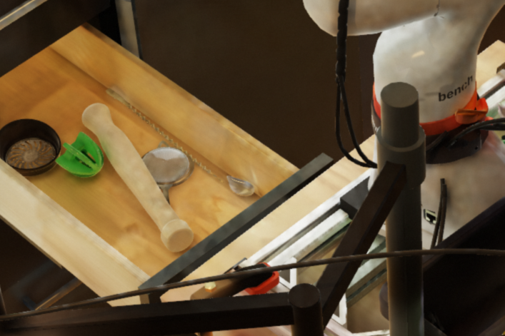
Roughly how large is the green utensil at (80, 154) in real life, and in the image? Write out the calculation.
Physical span ≈ 6.1 cm
Endpoints: (63, 143), (101, 169)
Span in the image = sqrt((101 - 63)^2 + (169 - 143)^2) = 46 px
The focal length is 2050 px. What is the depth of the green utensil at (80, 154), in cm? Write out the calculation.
Distance = focal length * physical span / span in the image = 2050 * 6.1 / 46 = 271.8 cm
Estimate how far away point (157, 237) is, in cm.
267.6
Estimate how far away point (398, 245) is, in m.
1.947
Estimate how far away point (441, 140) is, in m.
2.255
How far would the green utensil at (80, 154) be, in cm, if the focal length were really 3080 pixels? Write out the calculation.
Distance = focal length * physical span / span in the image = 3080 * 6.1 / 46 = 408.4 cm
